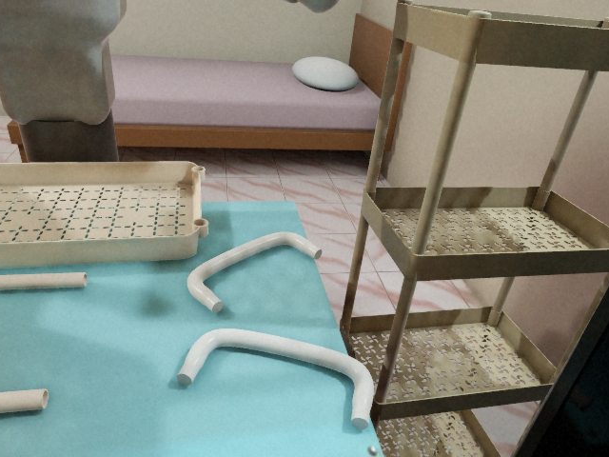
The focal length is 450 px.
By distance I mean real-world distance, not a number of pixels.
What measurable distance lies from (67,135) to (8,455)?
586 mm

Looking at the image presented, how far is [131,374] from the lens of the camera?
19.15 inches

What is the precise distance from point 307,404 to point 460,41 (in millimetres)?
390

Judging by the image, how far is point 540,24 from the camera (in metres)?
0.415

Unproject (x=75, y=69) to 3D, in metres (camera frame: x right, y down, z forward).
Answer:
(-0.393, -0.272, 0.768)

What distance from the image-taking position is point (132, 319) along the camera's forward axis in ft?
1.823

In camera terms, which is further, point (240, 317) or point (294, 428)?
point (240, 317)

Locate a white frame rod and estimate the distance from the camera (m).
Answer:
(10, 282), 0.568 m

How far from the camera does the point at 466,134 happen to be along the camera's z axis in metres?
1.883

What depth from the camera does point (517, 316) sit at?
63.13 inches

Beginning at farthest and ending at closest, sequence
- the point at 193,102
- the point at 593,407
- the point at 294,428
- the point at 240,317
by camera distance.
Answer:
1. the point at 193,102
2. the point at 240,317
3. the point at 294,428
4. the point at 593,407

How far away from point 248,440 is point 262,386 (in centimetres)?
6.5

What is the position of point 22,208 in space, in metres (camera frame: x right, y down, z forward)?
(-0.463, -0.032, 0.732)

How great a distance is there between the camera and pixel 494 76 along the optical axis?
66.80 inches

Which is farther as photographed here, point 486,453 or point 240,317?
point 486,453

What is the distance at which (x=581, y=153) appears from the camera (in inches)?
51.75

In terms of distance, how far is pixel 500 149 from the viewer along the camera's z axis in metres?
1.669

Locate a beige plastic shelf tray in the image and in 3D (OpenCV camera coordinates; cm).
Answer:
(2, 249), at (-40.0, 2.9, 59.0)

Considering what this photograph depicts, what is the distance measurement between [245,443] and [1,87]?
725 millimetres
